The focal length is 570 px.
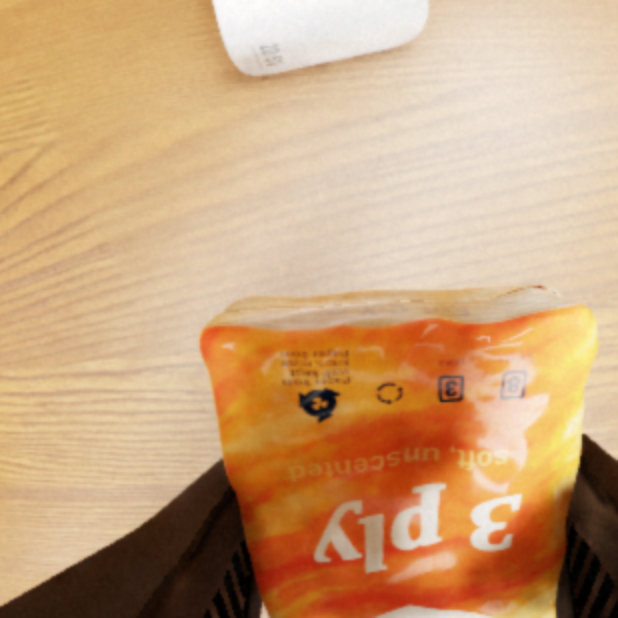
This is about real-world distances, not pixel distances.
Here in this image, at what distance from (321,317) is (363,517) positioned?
29 mm

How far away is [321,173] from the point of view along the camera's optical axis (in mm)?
272

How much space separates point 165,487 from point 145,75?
220 millimetres

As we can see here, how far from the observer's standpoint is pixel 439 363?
0.223 ft

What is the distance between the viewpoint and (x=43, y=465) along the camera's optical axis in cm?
30.8

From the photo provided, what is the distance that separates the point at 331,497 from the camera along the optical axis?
0.249ft

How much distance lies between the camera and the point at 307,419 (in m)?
0.071

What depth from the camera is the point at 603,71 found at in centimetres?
25.2

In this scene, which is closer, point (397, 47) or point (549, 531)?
point (549, 531)

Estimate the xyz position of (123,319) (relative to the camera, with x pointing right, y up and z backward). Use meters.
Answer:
(-0.099, -0.006, -0.291)

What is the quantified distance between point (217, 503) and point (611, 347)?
0.264 metres

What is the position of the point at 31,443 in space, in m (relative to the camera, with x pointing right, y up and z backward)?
(-0.168, -0.080, -0.307)

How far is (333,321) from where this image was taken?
7.2 centimetres

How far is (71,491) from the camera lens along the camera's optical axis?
309mm

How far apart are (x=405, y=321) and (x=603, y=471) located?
0.124ft

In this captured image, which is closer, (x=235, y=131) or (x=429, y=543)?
(x=429, y=543)

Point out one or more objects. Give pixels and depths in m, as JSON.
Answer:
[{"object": "orange tissue pack", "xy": [349, 527], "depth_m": 0.077}]
